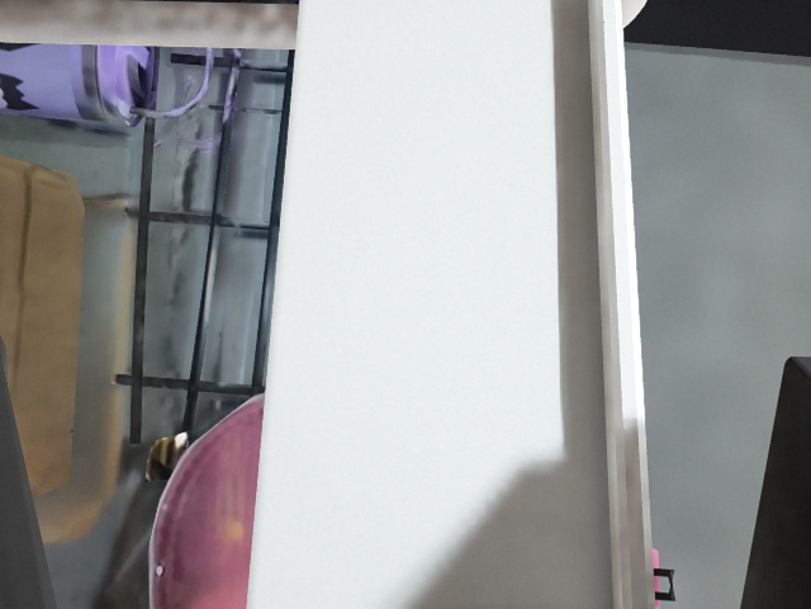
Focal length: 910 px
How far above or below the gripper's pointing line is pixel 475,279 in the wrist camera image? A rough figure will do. 1 cm up in the tool frame.
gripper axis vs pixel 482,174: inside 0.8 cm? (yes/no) no
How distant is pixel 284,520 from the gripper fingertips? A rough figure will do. 2 cm, roughly.
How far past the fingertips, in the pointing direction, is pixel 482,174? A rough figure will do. It's 3 cm.
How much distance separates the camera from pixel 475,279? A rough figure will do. 9 cm, roughly.
